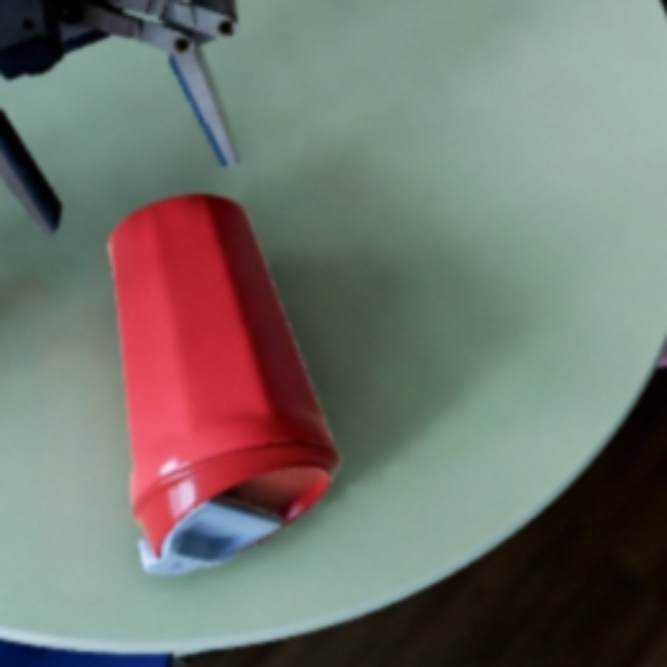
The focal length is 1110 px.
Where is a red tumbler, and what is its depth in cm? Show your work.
Position in the image: (195, 341)
Endpoints: (123, 357), (286, 314)
Size in the image = √((286 - 123)² + (357 - 314)²) = 169 px
Actual size ≈ 7.1 cm
Distance = focal length × actual size / size in the image = 1110 × 7.1 / 169 = 46.6 cm
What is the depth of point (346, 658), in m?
1.114
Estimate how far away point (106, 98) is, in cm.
58.3
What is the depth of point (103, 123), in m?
0.576
